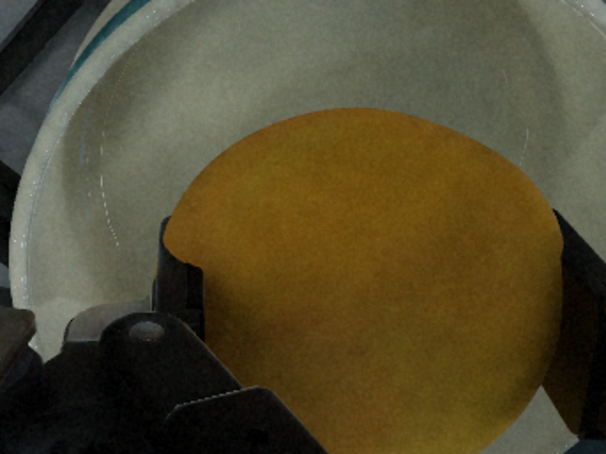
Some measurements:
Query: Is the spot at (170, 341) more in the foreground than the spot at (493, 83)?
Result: yes
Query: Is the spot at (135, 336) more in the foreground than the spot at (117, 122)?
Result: yes
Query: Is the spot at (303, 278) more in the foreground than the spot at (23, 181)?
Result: yes
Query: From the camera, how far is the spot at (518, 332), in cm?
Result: 13.7
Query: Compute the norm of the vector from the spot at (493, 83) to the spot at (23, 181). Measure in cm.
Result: 11.4
